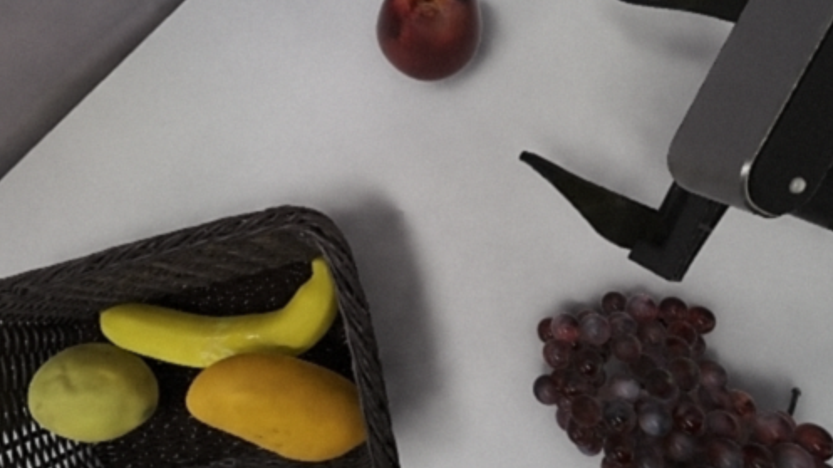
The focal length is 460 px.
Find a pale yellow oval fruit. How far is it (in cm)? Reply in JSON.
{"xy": [62, 396], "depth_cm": 30.3}
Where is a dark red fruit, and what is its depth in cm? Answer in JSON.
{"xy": [414, 39], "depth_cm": 28.3}
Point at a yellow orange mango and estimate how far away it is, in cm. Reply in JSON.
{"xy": [277, 408], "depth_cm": 28.1}
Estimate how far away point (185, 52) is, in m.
0.375
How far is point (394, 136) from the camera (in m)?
0.354
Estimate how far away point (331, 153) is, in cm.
35.9
